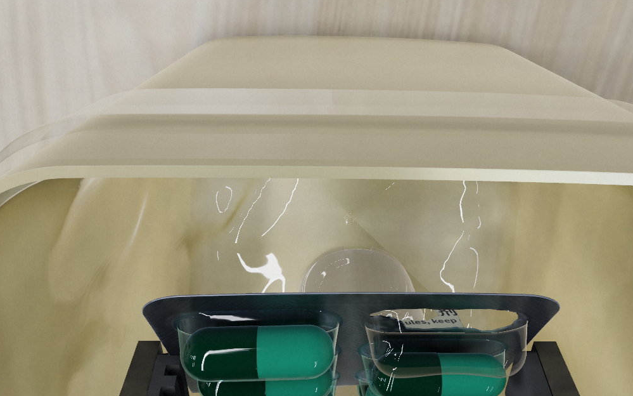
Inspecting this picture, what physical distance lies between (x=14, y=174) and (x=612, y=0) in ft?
0.700

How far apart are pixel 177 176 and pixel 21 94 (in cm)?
18.1

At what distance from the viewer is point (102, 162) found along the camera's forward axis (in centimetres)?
9.7

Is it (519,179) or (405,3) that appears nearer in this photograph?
(519,179)

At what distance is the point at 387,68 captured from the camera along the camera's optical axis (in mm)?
173

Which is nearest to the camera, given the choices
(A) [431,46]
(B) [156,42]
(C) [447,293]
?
(C) [447,293]

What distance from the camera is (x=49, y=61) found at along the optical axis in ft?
0.788

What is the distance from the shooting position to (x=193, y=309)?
0.084 metres

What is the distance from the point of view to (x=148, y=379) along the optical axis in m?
0.095

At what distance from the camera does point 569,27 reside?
0.231 m

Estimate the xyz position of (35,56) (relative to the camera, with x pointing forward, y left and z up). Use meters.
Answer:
(0.239, 0.107, 0.054)

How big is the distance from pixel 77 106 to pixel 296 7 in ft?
0.311

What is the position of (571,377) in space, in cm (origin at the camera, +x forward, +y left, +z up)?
(9.5, -3.9, -2.7)

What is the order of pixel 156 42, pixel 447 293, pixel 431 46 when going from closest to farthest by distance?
pixel 447 293 → pixel 431 46 → pixel 156 42

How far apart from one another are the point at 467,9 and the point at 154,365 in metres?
0.181

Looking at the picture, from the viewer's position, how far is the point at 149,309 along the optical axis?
8.3cm

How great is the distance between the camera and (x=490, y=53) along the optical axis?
8.21 inches

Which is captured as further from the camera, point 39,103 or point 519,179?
point 39,103

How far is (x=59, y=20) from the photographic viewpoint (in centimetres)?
23.4

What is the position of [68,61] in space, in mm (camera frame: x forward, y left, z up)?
(240, 95, 52)

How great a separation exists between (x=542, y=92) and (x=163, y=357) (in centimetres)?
10.7

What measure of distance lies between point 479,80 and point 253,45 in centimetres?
8.3
